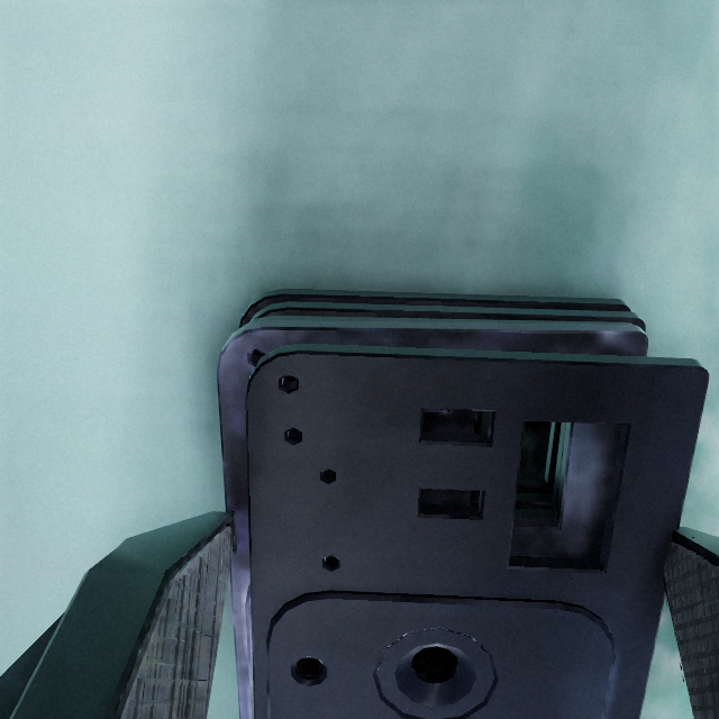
the black plate at (x=448, y=585) depth: 105 mm
the spot at (x=694, y=151) depth: 104 mm
the spot at (x=694, y=35) depth: 99 mm
the spot at (x=440, y=510) depth: 102 mm
the spot at (x=19, y=607) depth: 134 mm
the spot at (x=488, y=258) depth: 110 mm
range to the spot at (x=5, y=582): 132 mm
range to the spot at (x=309, y=633): 107 mm
